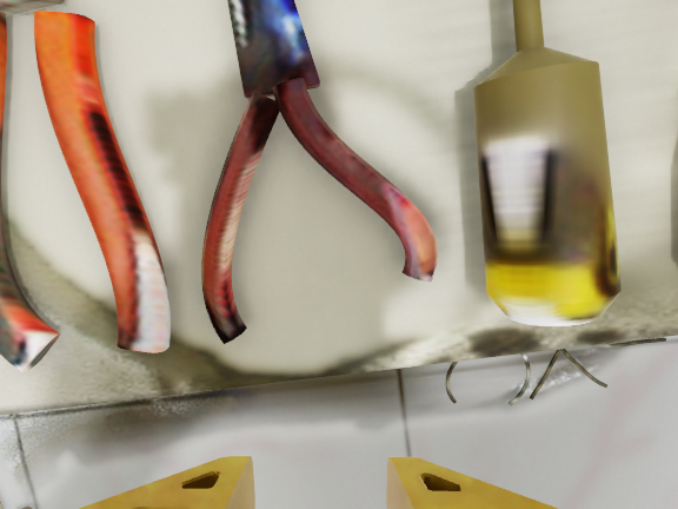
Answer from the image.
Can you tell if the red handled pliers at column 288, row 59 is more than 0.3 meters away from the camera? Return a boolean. False
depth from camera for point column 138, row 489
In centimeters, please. Approximately 7.5 centimeters.
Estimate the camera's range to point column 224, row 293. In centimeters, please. Depth: 17.8 centimeters.
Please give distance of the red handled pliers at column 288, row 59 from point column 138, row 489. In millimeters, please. About 138 millimeters apart.
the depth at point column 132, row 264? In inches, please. 6.8 inches from the camera.
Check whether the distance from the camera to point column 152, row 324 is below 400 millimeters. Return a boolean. True
